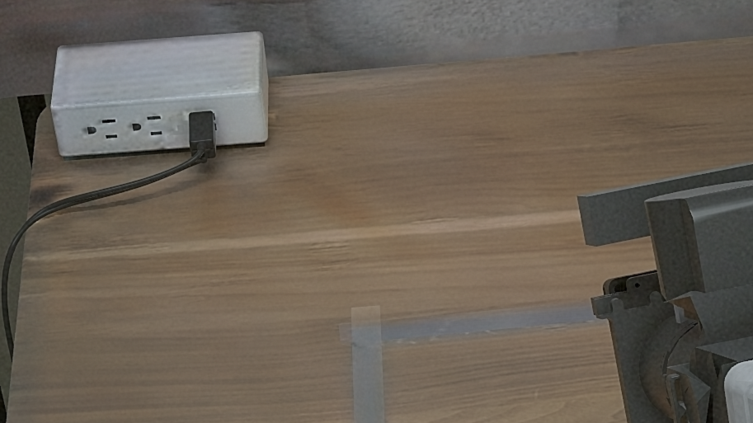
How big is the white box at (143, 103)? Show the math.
Physical size ≈ 14.3 cm
Edge pixels: (51, 110), (267, 94)
Apparent size = √((267 - 51)² + (110 - 94)²) = 217 px
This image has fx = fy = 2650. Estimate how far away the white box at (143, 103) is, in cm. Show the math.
Depth = focal length × physical size / apparent size = 2650 × 14.3 / 217 = 174.6 cm
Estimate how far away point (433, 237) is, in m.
1.69
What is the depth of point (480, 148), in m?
1.76
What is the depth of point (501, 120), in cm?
177.7
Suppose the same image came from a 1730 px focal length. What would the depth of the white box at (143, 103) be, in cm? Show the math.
Depth = focal length × physical size / apparent size = 1730 × 14.3 / 217 = 114.0 cm
